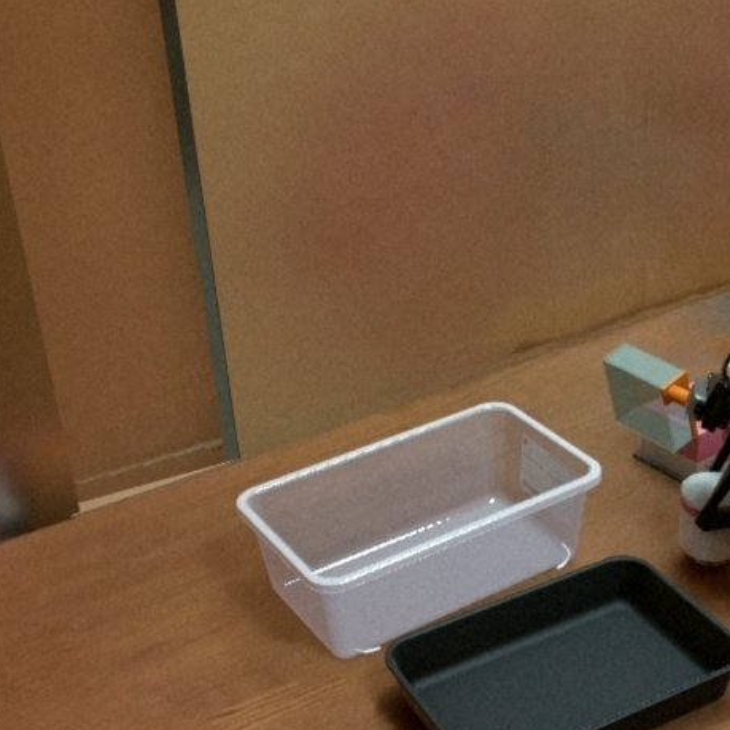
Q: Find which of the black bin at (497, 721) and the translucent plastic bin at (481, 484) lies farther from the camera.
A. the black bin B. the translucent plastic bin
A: B
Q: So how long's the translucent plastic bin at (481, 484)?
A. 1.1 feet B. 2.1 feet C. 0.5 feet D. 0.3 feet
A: A
